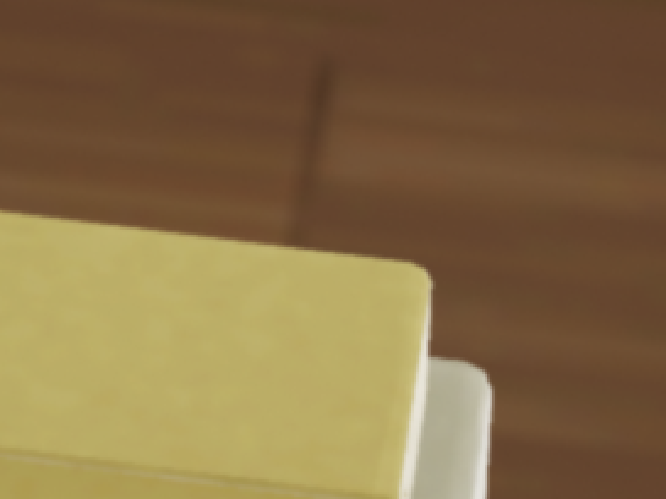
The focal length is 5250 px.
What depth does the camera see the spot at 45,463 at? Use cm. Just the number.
85.4
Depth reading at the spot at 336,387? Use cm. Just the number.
84.8
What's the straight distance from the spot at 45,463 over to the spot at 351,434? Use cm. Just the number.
5.1
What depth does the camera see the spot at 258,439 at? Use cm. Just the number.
84.3
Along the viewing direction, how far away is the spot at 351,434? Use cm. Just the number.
84.4
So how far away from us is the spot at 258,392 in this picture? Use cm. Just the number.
84.8
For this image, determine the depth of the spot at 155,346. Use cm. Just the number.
85.2
